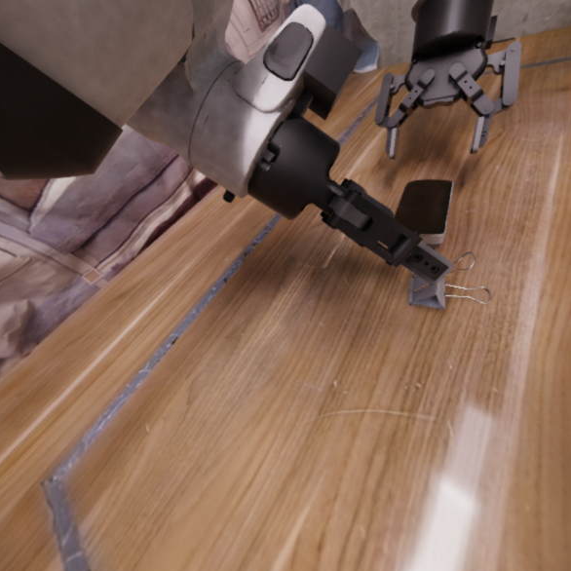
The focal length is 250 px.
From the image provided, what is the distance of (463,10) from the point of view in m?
0.239

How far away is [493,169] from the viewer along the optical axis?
366 mm

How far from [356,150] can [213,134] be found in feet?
1.501

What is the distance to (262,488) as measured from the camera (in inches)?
8.91

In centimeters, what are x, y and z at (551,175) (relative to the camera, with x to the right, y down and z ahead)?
(34.8, -14.8, 32.8)

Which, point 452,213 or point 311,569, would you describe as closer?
point 311,569

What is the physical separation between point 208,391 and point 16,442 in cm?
27.8

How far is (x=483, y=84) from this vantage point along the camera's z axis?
0.527 m

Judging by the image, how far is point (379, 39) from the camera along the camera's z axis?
77.3cm

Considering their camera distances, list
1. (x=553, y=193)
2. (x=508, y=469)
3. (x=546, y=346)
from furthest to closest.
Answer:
(x=553, y=193)
(x=546, y=346)
(x=508, y=469)

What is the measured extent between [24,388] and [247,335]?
0.374 metres

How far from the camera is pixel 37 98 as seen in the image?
0.072 metres

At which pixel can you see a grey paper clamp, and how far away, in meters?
(421, 286), 0.272 meters

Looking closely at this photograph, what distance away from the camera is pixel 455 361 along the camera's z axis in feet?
0.781

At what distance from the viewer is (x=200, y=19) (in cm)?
11.1

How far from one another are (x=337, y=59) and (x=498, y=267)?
10.58 inches

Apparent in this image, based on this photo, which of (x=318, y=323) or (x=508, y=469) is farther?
(x=318, y=323)

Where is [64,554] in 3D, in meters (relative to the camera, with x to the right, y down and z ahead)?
(-0.202, 0.241, 0.241)
